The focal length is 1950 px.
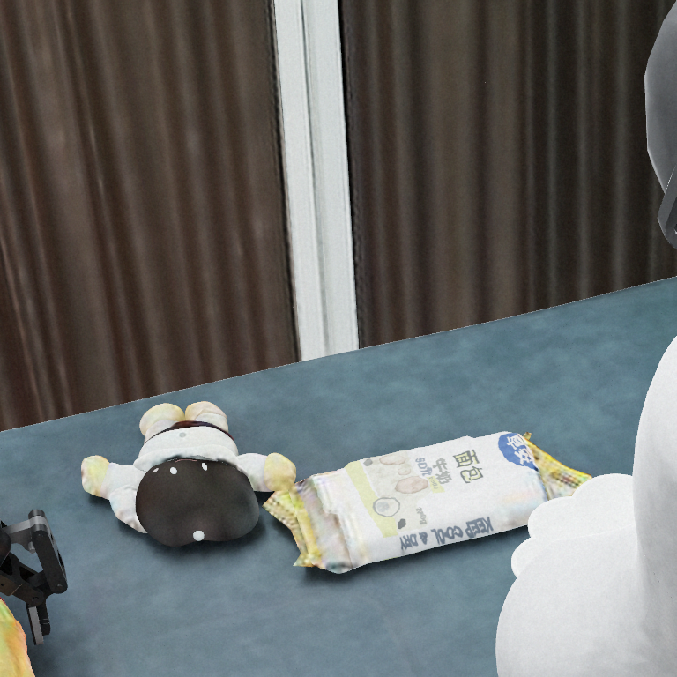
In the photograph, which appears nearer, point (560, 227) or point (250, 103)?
point (250, 103)

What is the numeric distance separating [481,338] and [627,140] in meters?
0.27

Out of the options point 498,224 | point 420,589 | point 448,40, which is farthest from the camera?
point 498,224

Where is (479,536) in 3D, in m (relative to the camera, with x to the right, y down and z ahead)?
(0.109, 0.152, 1.494)

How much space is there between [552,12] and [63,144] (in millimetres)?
452

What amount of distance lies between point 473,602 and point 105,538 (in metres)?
0.30

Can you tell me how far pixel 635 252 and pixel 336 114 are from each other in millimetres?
375

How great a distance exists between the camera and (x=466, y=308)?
1894mm

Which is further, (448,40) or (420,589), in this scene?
(448,40)

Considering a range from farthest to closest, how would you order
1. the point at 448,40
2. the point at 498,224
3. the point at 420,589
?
1. the point at 498,224
2. the point at 448,40
3. the point at 420,589

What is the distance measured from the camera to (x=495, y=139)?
1.80m

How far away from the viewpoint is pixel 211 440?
5.109ft

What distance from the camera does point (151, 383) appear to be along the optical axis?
72.89 inches

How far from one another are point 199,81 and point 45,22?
0.15m

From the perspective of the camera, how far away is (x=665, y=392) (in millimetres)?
639

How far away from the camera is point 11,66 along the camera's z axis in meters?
1.64

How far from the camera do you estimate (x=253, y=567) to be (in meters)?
1.49

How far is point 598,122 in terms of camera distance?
6.000ft

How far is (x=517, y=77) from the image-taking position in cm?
177.4

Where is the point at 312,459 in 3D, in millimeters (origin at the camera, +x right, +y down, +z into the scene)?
(-21, 100, 1601)

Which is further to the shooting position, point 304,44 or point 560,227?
point 560,227

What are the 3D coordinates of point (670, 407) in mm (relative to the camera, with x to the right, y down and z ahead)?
(108, 23, 635)

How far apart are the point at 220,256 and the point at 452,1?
1.037 feet
